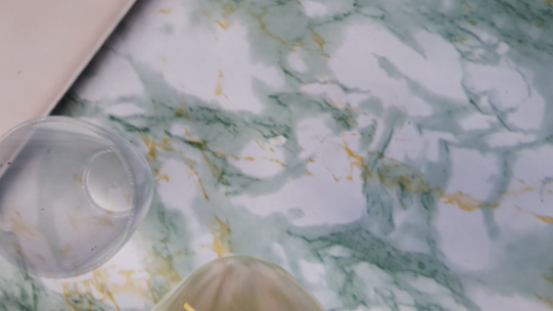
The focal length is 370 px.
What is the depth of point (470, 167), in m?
0.238
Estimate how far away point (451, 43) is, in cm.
23.6
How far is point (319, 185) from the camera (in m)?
0.240
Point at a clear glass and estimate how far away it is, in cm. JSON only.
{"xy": [81, 207], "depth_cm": 23.5}
